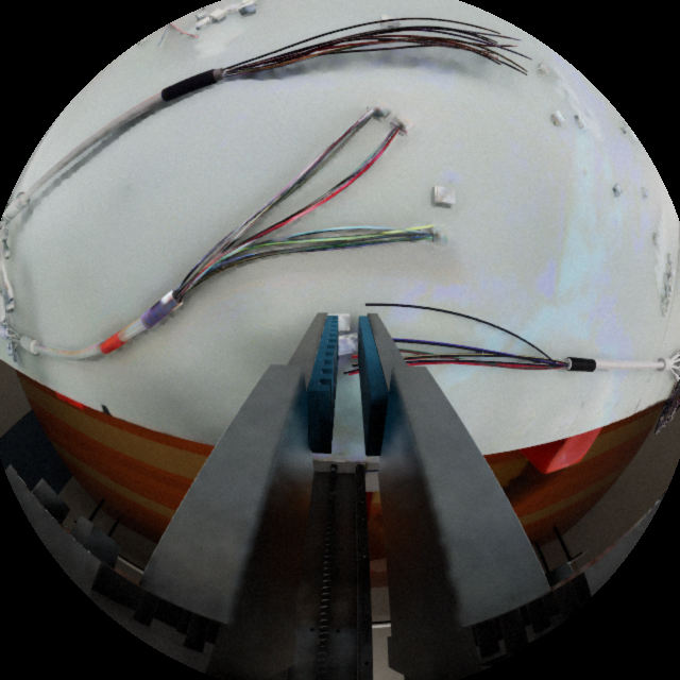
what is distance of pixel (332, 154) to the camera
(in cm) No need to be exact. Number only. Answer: 7
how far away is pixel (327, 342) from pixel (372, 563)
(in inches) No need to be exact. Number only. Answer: 69
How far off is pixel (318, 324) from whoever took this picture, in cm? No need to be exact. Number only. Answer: 7
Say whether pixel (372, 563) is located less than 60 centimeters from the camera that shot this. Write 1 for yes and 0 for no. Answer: 0
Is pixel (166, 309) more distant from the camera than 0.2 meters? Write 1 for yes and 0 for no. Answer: 0
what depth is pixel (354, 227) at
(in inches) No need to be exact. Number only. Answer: 3
